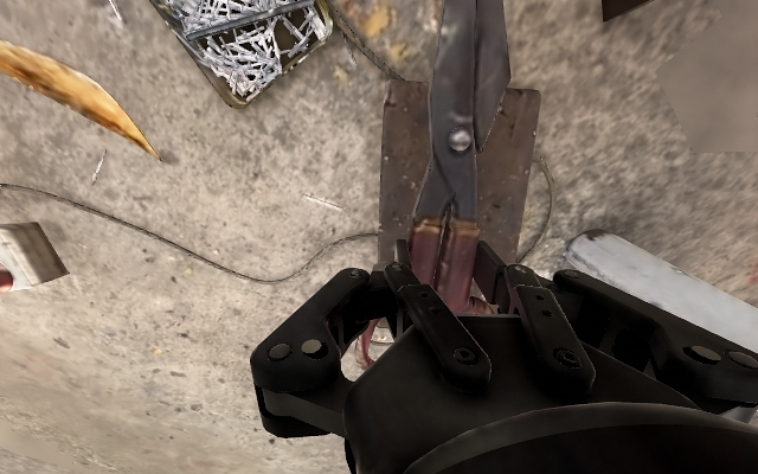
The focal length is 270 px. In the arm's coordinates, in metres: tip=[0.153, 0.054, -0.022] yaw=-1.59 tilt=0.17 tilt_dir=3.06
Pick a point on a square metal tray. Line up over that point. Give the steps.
Square metal tray: pixel (284, 58)
Where the gripper would land: (426, 209)
Offset right in the picture ≈ -0.116 m
Offset up in the picture ≈ 0.106 m
Picture right, in the arm's axes = (cos(yaw), sin(yaw)) = (cos(-1.59), sin(-1.59)) = (-0.019, -1.000)
Picture up, in the arm's axes = (-sin(yaw), cos(yaw)) = (1.000, -0.019)
Move = offset right · picture right + offset up · picture up = -0.116 · (-0.019, -1.000) + 0.106 · (1.000, -0.019) = (0.108, 0.114) m
Goal = tip + move = (0.153, 0.054) + (0.108, 0.114) = (0.261, 0.168) m
Distance to move = √(0.108² + 0.114²) = 0.157 m
Lined up before moving (within 0.02 m)? 0.157 ≥ 0.02, so no
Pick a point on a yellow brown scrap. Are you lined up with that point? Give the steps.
Yellow brown scrap: pixel (95, 101)
Where the gripper would land: (426, 209)
Offset right in the picture ≈ -0.285 m
Offset up in the picture ≈ 0.075 m
Picture right, in the arm's axes = (cos(yaw), sin(yaw)) = (cos(-1.59), sin(-1.59)) = (-0.019, -1.000)
Picture up, in the arm's axes = (-sin(yaw), cos(yaw)) = (1.000, -0.019)
Move = offset right · picture right + offset up · picture up = -0.285 · (-0.019, -1.000) + 0.075 · (1.000, -0.019) = (0.080, 0.284) m
Goal = tip + move = (0.153, 0.054) + (0.080, 0.284) = (0.233, 0.338) m
Distance to move = √(0.080² + 0.284²) = 0.295 m
Lined up (within 0.02 m)? 0.295 ≥ 0.02, so no
